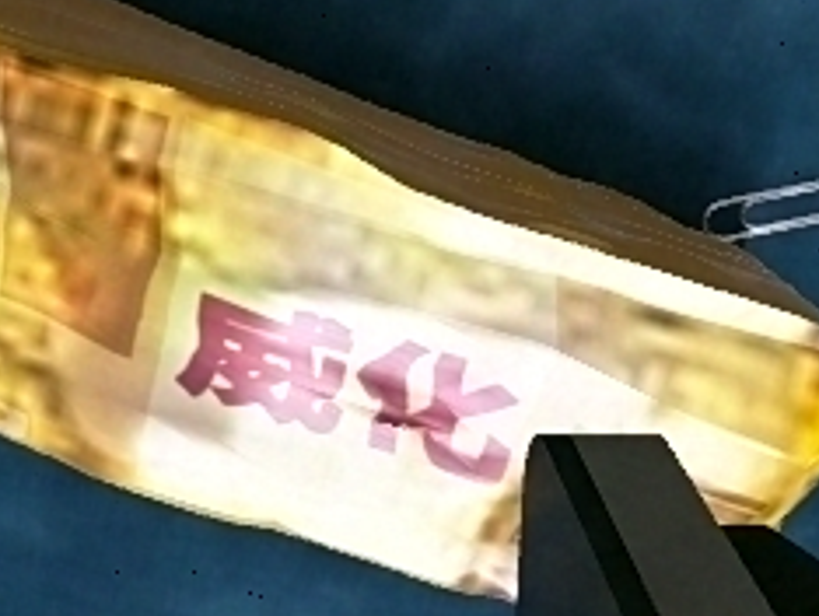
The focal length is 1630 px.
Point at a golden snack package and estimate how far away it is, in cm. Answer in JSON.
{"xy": [365, 376], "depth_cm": 23.7}
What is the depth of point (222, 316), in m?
0.23
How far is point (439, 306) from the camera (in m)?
0.23
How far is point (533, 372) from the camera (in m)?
0.24
